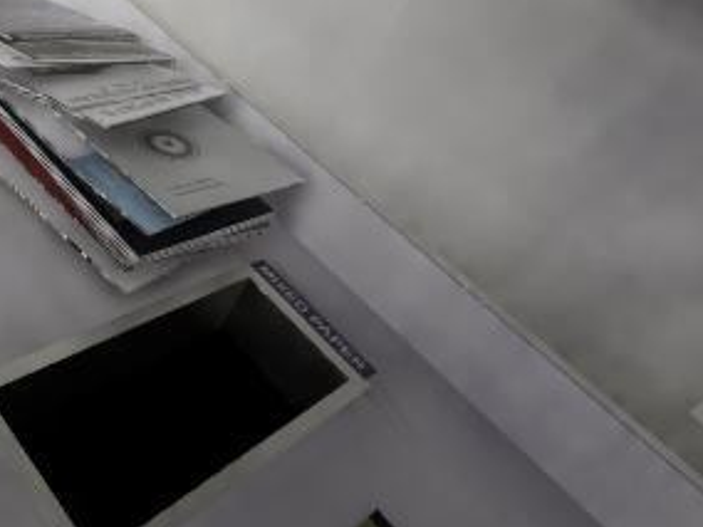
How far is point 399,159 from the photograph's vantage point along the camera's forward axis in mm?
834

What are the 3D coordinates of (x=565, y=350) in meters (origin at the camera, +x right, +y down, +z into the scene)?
(0.200, 0.080, 0.802)

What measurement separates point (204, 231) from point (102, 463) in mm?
530

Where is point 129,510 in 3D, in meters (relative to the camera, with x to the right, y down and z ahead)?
(-0.346, 0.381, 1.140)

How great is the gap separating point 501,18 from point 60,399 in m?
0.556

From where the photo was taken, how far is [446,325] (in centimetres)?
84.2

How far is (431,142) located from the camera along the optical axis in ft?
2.651

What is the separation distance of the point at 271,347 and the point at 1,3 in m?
0.621

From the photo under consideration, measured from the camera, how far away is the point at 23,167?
2.435 ft

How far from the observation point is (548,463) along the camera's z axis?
0.828 metres

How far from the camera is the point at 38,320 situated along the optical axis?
2.058 feet

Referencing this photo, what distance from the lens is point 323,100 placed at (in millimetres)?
862

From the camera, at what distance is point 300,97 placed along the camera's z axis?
0.878m
